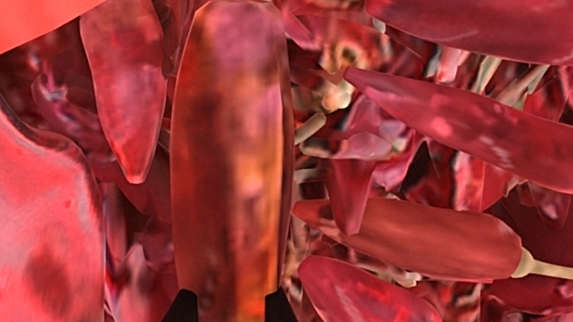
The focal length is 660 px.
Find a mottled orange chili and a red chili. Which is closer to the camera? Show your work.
Mottled orange chili: at (232, 227), depth: about 11.7 cm
Red chili: at (487, 240), depth: about 20.2 cm
Depths: 11.7 < 20.2
Closer to the camera: mottled orange chili
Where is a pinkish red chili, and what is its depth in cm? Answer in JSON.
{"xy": [138, 109], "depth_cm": 16.0}
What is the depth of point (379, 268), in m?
0.217
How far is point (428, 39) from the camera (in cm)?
17.1
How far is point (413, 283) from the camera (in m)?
0.225
